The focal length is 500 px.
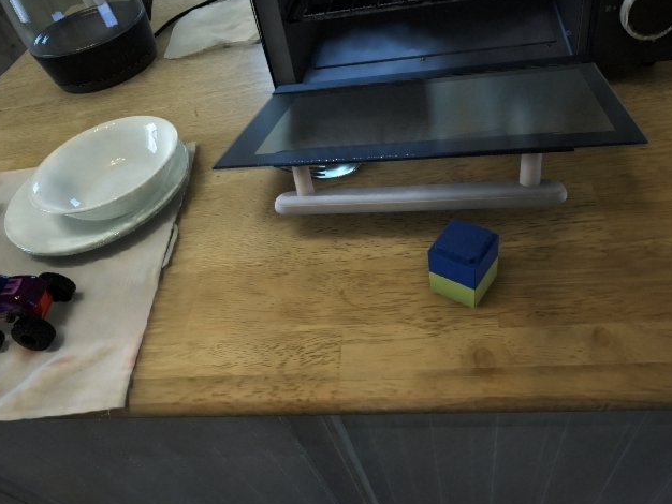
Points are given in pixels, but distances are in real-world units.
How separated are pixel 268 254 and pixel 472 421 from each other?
0.20 m

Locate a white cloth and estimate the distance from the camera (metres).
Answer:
(202, 27), 0.686 metres

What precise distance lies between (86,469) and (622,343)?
535 mm

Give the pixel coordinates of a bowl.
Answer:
[85,189]

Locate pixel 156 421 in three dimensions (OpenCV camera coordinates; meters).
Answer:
(-0.155, 0.147, 0.435)

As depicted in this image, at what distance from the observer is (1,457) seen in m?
0.53

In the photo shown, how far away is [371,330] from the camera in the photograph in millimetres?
325

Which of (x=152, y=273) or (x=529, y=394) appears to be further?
(x=152, y=273)

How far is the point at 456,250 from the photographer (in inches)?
11.83

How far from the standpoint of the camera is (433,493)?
0.53m

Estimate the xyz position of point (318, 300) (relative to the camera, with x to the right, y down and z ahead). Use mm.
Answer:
(-12, 34, 350)

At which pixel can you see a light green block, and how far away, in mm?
[469,299], 318 mm

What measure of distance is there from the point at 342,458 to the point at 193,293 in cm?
19.8

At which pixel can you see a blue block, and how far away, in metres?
(471,251), 0.298 metres

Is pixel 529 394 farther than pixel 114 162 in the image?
No

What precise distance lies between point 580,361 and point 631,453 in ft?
0.64

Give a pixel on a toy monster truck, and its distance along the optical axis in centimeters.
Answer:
(27, 332), 34.8 centimeters

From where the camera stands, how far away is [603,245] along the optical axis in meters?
0.34

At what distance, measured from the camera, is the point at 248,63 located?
2.039 feet

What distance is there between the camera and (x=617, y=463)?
1.423 ft

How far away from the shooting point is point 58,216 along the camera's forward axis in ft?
1.52

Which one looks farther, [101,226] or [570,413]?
[101,226]
